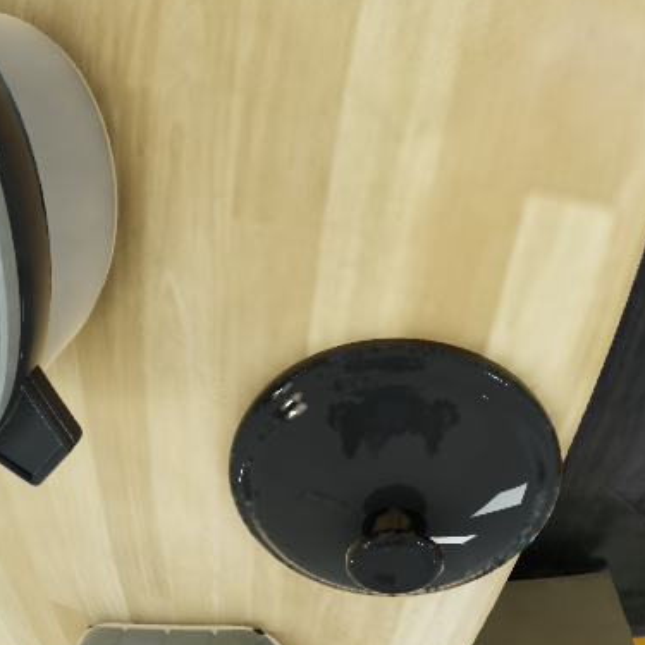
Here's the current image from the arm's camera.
Measured from the camera, the pot lid @ x=434, y=458 is 16.0 cm away.
The camera depth at point x=73, y=494 is 21.3 cm.
Comparing point x=358, y=427 and point x=165, y=582, the more distant object is point x=165, y=582.
From the viewpoint of this photo, point x=341, y=332 is 16.3 cm away.
The nearer to the camera, of point x=196, y=422 and point x=355, y=384, is point x=355, y=384.
From the lens, point x=501, y=496 is about 16.6 cm away.
In the real scene, point x=501, y=496 and the pot lid @ x=434, y=458 are separated by 3.0 cm, point to point.
